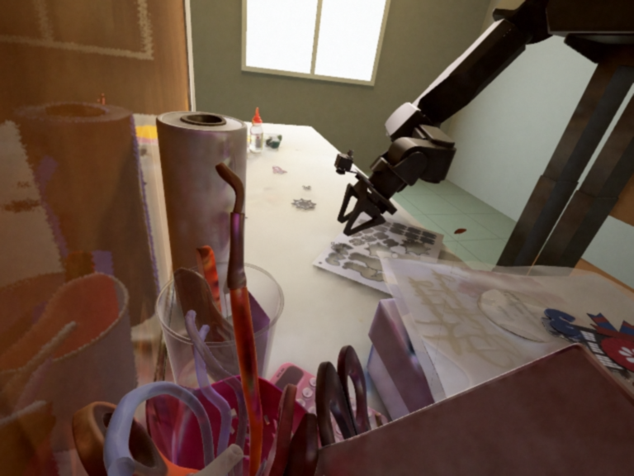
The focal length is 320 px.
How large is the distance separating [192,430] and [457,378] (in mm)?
211

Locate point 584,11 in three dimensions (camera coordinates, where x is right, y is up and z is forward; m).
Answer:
(0.482, 0.406, 0.580)

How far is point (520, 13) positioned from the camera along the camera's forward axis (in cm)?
67.3

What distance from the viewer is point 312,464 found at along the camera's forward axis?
15.0 centimetres

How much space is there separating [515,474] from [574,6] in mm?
836

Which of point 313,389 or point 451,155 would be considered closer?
point 313,389

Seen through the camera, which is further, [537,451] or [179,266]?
[179,266]

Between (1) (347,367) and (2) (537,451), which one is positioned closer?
(2) (537,451)

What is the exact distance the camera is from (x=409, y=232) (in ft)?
2.496

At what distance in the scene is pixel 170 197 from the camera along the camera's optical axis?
36.7 centimetres

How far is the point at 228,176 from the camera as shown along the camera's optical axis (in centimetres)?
22.9

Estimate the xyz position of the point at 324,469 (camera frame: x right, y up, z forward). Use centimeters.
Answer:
(0.4, -10.9, 15.1)

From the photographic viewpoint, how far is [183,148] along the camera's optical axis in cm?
33.0

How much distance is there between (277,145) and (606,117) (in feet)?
3.064

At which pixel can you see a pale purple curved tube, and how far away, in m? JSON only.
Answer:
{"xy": [188, 321], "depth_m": 0.260}

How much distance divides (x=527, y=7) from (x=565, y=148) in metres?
0.312

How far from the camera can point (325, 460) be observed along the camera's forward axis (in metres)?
0.148

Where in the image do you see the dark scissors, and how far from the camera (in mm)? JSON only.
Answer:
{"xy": [332, 383], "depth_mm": 176}

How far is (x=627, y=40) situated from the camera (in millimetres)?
583
